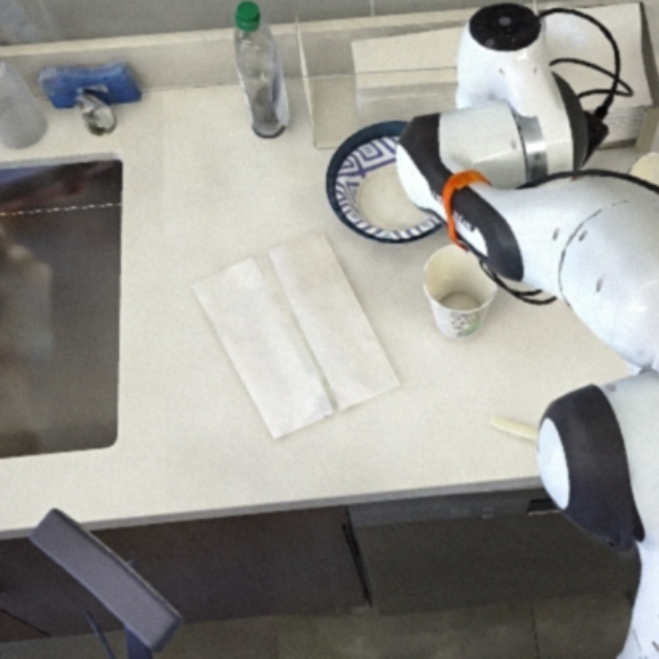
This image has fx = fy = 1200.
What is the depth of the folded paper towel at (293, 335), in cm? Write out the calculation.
Physical size ≈ 16.9 cm
Edge pixels: (234, 366), (358, 303)
Size in the image = √((358 - 234)² + (366 - 303)²) = 139 px
Depth = focal length × physical size / size in the image = 1200 × 16.9 / 139 = 145.9 cm
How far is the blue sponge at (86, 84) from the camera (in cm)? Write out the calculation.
Physical size ≈ 12.0 cm
Edge pixels: (41, 89), (135, 80)
Size in the image = √((135 - 41)² + (89 - 80)²) = 94 px
Depth = focal length × physical size / size in the image = 1200 × 12.0 / 94 = 153.2 cm
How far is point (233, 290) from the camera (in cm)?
150.0
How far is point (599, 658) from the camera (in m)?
2.145
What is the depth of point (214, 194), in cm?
156.1
